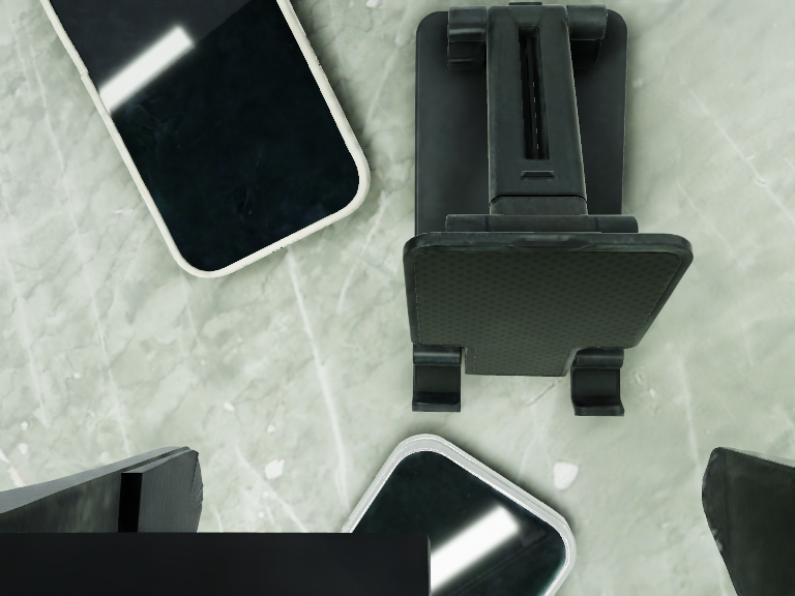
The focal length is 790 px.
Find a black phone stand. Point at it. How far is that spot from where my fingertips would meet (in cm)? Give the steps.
Where the fingertips would meet: pixel (459, 440), depth ~ 13.2 cm
Black phone stand: pixel (546, 150), depth ~ 22.1 cm
Ahead = object depth - fingertip depth = 22.1 - 13.2 = 8.9 cm
Right of the fingertips ~ 3.1 cm
Down from the fingertips ~ -6.5 cm
Distance = sqrt(ahead**2 + right**2 + down**2) = sqrt(8.9**2 + 3.1**2 + (-6.5)**2) = 11.4 cm
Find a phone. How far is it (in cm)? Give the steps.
Location: (237, 171)
Edges: (117, 146), (312, 48)
Size in pixels = sqrt((312 - 117)**2 + (146 - 48)**2) = 218 px
Actual size ~ 7.6 cm
Distance from the camera = focal length * actual size / size in pixels = 790 * 7.6 / 218 = 27.5 cm
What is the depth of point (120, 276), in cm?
29.3
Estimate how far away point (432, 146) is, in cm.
27.3
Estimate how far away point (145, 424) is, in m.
0.298
